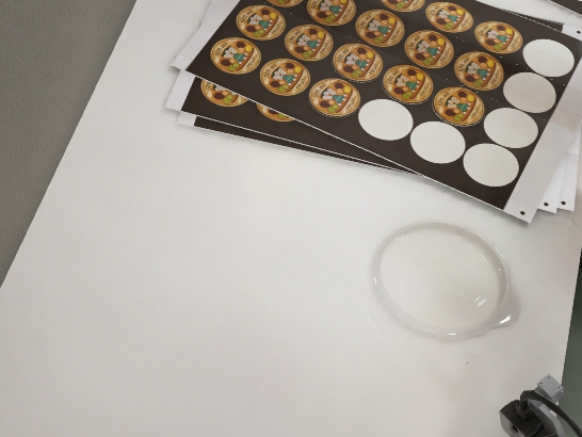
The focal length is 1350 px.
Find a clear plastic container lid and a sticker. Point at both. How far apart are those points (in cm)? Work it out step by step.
Clear plastic container lid: pixel (427, 292), depth ≈ 140.9 cm
Sticker: pixel (337, 92), depth ≈ 157.1 cm
Difference in the image plane ≈ 24.3 cm
Depth difference = 157.1 − 140.9 = 16.2 cm
Straight-line distance = √(difference in the image plane² + depth difference²) = √(24.3² + 16.2²) = 29.2 cm
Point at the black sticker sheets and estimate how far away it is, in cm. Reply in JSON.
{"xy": [188, 93], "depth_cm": 154.7}
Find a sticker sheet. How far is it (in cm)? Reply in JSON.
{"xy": [276, 16], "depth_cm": 163.7}
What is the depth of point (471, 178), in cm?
151.4
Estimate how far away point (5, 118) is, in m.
1.234
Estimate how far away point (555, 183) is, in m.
1.527
